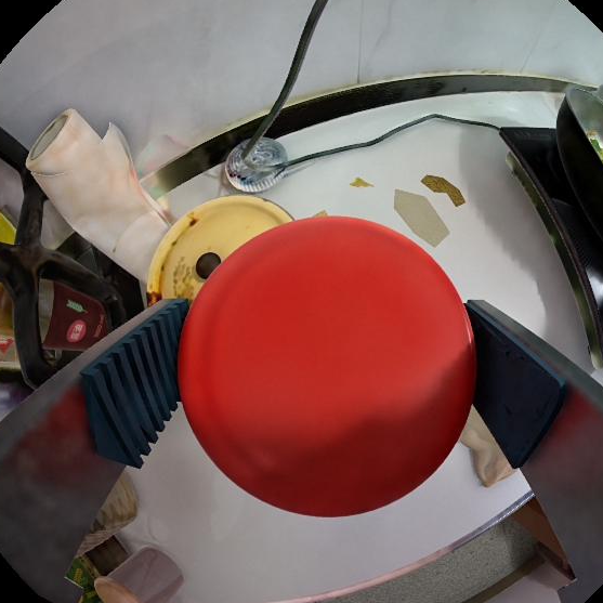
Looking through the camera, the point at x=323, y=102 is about 11.9 inches away.
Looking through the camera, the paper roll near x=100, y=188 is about 8.1 inches away.
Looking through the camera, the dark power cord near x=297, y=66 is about 5.0 inches away.
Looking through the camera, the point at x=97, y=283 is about 9.0 inches away.
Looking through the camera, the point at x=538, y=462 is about 1.2 inches away.
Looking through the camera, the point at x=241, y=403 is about 2.2 inches away.
